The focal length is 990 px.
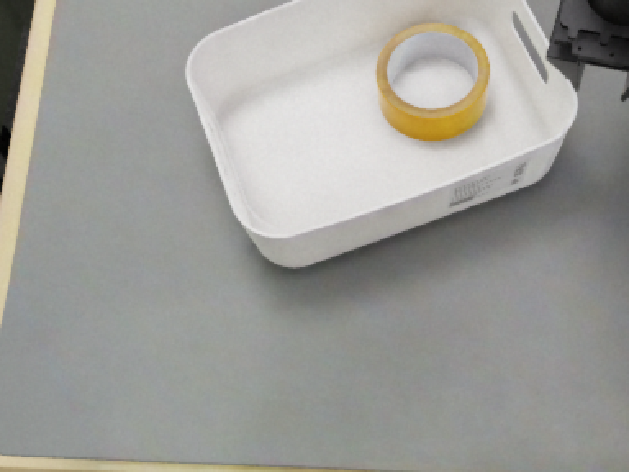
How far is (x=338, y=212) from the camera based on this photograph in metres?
0.828

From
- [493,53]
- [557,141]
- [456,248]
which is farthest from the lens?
[493,53]

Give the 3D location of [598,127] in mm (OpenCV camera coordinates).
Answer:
(240, -92, 839)

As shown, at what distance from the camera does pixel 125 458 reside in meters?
0.766

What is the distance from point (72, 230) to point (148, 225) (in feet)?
0.221

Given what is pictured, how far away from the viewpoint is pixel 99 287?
82.8 centimetres

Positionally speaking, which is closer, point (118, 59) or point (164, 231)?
point (164, 231)

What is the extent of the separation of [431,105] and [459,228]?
0.118 metres

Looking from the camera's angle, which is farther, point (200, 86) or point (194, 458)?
point (200, 86)

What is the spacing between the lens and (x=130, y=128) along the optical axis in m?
0.889

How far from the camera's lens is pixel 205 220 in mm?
843

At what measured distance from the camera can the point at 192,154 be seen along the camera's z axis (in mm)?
870

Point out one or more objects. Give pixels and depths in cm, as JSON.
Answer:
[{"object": "yellow tape roll", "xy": [407, 49], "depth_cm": 85.8}]

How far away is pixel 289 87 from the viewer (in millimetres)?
883

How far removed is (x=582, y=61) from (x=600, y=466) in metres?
0.295

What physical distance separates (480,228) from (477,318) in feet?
0.257

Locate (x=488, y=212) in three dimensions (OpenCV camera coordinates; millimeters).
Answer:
(144, -20, 818)

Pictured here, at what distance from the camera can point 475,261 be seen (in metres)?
0.801
